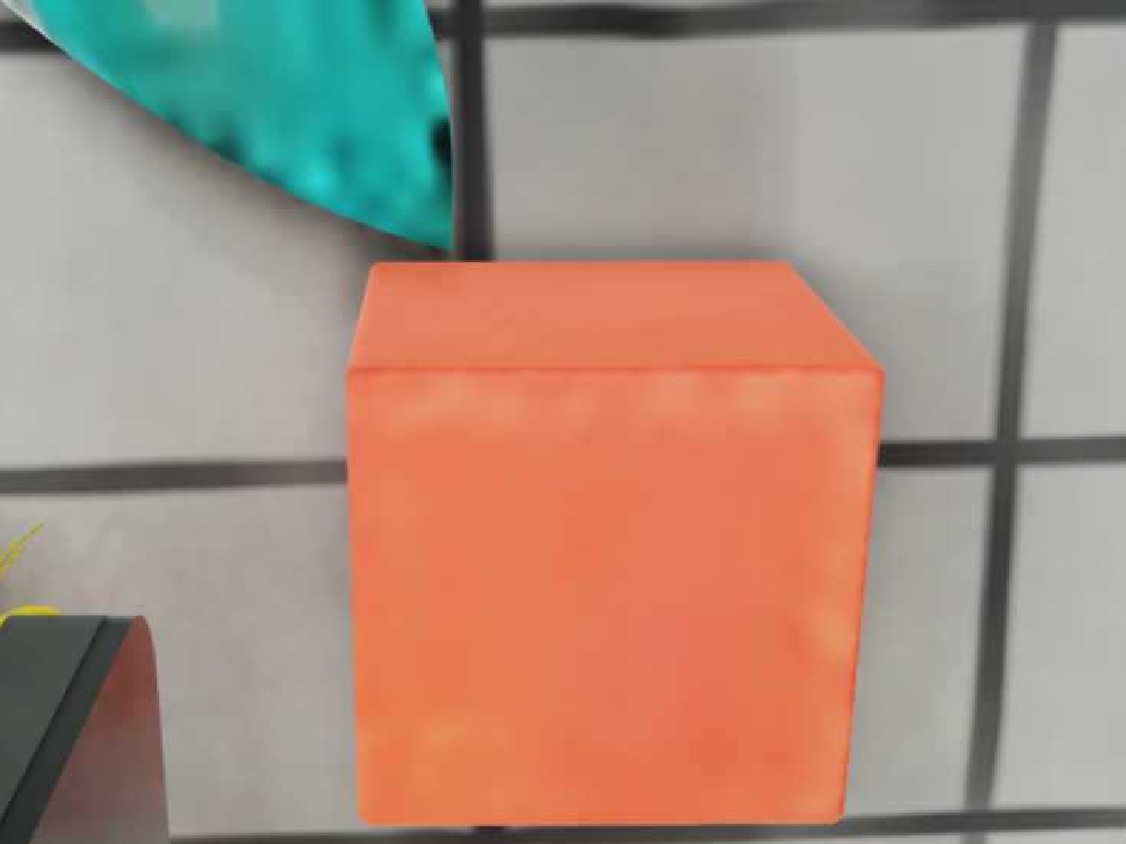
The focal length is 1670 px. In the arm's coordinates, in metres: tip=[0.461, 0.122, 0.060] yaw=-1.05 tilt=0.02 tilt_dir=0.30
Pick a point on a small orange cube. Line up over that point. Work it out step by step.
Small orange cube: at (652, 529)
Where the gripper would land: (616, 601)
Gap right in the picture ≈ 0.002 m
Gap up in the picture ≈ 0.006 m
Picture right, in the arm's axes = (cos(yaw), sin(yaw)) = (cos(-1.05), sin(-1.05)) = (0.498, -0.867)
Picture up, in the arm's axes = (-sin(yaw), cos(yaw)) = (0.867, 0.498)
Move = gap right × picture right + gap up × picture up = 0.002 × (0.498, -0.867) + 0.006 × (0.867, 0.498) = (0.006, 0.001) m
Target = tip + move = (0.461, 0.122) + (0.006, 0.001) = (0.467, 0.123) m
Length of the move = √(0.006² + 0.001²) = 0.006 m
Lined up already (within 0.02 m)? 0.006 < 0.02, so yes
